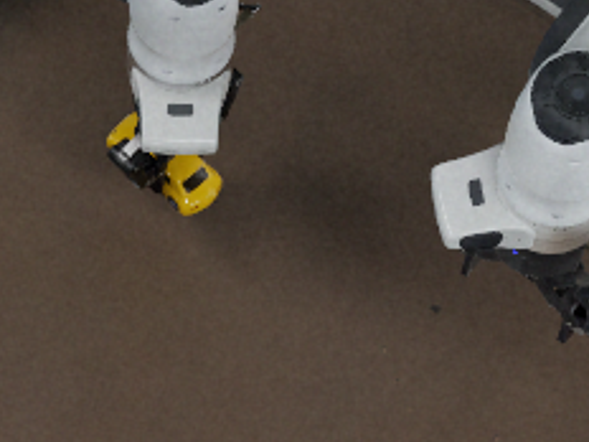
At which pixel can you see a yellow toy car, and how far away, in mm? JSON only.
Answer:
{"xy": [186, 174], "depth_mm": 4467}

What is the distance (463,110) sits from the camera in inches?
181.42

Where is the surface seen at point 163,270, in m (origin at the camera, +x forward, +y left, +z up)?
(4.529, 0.113, -0.043)

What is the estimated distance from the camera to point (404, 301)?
4525 mm

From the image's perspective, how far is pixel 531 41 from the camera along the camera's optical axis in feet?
15.224

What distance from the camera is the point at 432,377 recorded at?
448.7 cm

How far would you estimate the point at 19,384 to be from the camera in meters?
4.477

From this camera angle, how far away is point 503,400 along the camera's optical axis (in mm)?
4477

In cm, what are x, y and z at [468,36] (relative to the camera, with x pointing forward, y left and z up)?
(464.0, -15.4, 16.3)

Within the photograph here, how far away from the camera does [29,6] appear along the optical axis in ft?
15.213

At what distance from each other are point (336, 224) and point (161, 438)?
254mm

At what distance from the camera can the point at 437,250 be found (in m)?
4.547

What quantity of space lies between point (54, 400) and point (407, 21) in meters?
0.481
